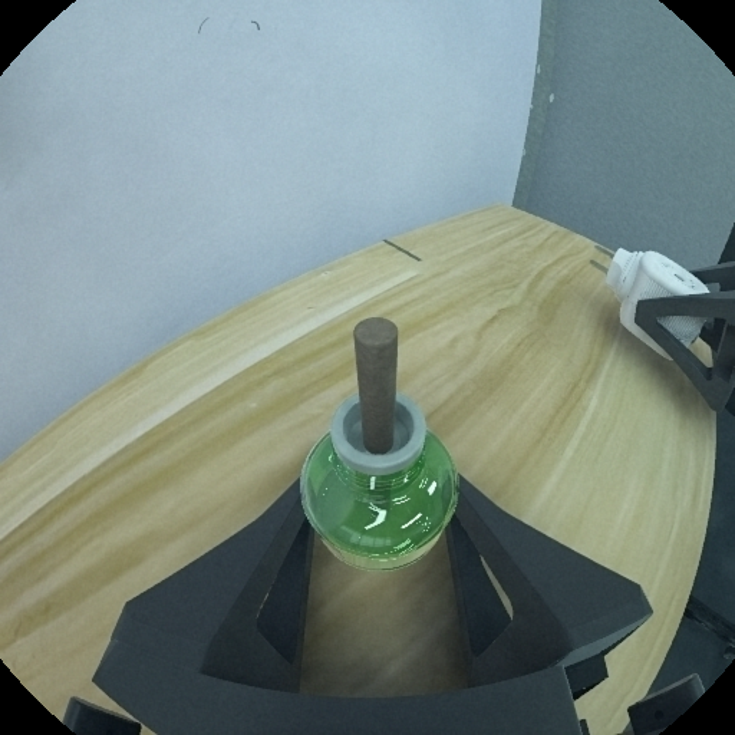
Input: The white mosquito repellent heater at pixel (629, 267) is how far from the camera in centimeters? Tell me briefly.
Output: Roughly 14.9 centimeters.
Input: How far is the spot at (652, 210) from me, looking through this camera in centimeters? Answer in a sentence.
Output: It's about 33.4 centimeters away.
Input: the depth at the green liquid bottle at pixel (376, 516) in centimeters? Tell me briefly.
Output: Maybe 7.3 centimeters.
